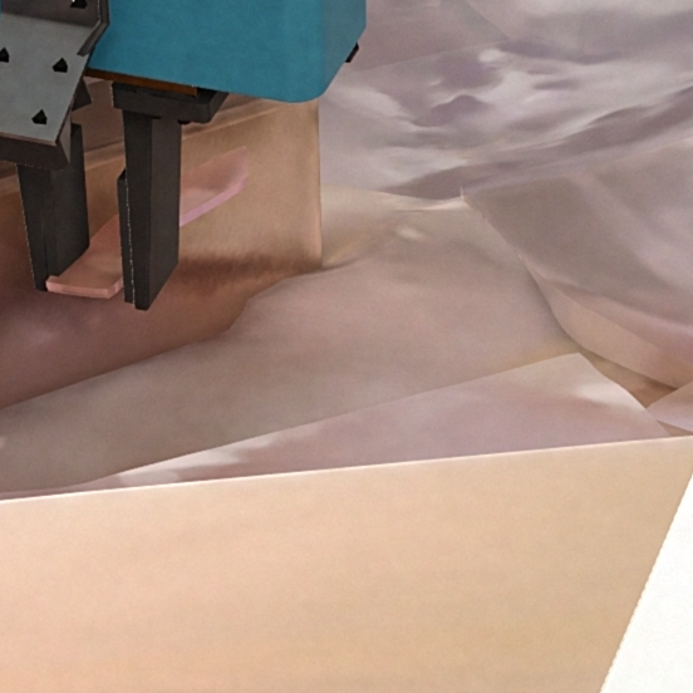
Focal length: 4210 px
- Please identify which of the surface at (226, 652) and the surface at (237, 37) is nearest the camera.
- the surface at (226, 652)
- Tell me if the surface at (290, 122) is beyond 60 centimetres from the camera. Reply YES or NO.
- YES
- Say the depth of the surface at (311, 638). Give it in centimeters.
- around 87.6 centimetres
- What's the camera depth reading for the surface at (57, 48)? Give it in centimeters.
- around 106.8 centimetres
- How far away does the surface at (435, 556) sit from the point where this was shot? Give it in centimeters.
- around 89.7 centimetres
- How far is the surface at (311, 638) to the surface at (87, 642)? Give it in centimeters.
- around 5.1 centimetres
